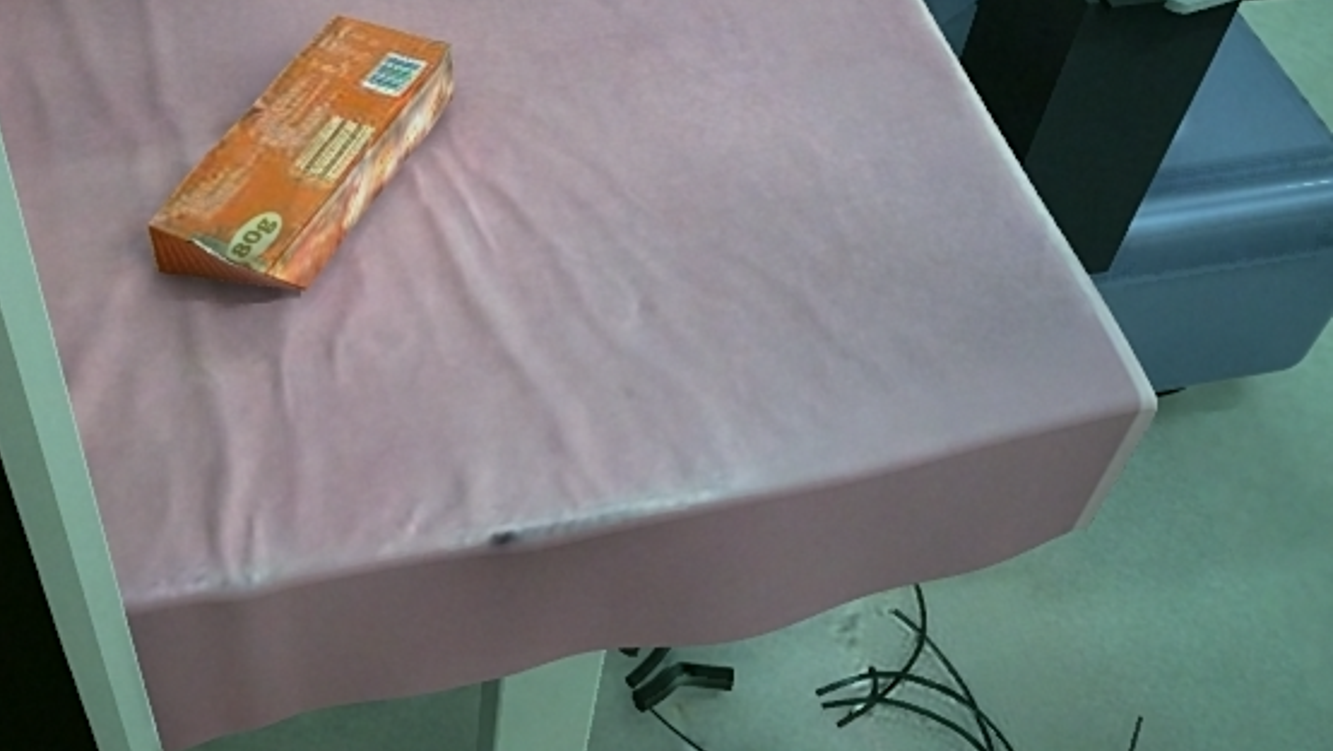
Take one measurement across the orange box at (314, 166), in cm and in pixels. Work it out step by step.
Real size ~ 9.9 cm
Edge pixels: (247, 111), (367, 209)
Apparent size = sqrt((367 - 247)**2 + (209 - 111)**2) = 155 px
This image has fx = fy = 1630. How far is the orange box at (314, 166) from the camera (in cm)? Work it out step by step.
Depth = focal length * real size / apparent size = 1630 * 9.9 / 155 = 104.1 cm
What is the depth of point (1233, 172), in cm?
167.3
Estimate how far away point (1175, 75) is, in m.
1.357
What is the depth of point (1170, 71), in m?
1.351
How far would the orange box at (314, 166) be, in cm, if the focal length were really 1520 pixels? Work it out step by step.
Depth = focal length * real size / apparent size = 1520 * 9.9 / 155 = 97.1 cm
